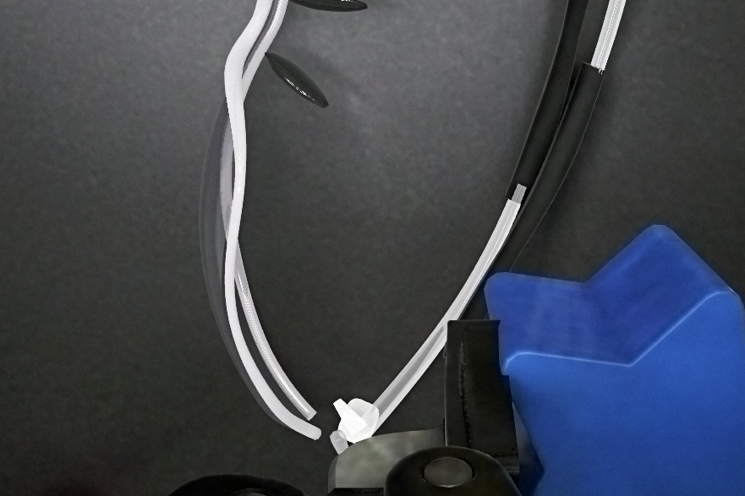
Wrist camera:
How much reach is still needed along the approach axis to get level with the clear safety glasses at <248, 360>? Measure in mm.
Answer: 52 millimetres forward.
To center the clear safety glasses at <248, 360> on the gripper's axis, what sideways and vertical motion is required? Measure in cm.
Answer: Go 6.0 centimetres to the left and 2.0 centimetres down.
